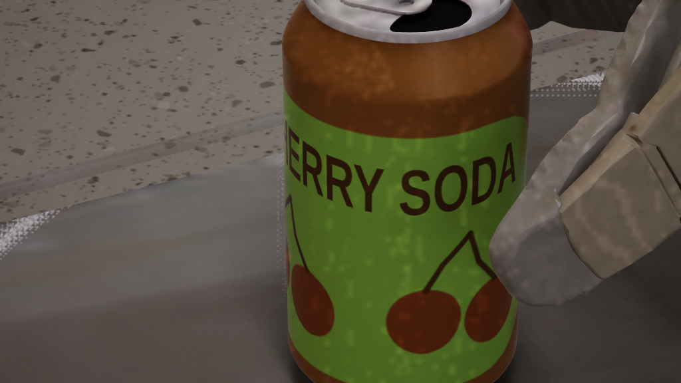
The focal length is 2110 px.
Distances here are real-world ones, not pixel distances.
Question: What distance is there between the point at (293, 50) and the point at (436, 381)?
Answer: roughly 101 mm

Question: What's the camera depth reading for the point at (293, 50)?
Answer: roughly 542 mm

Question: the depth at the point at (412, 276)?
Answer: roughly 554 mm

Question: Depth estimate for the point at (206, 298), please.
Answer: roughly 639 mm

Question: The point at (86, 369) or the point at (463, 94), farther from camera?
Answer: the point at (86, 369)

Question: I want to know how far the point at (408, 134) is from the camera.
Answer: roughly 531 mm

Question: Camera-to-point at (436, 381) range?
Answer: roughly 574 mm

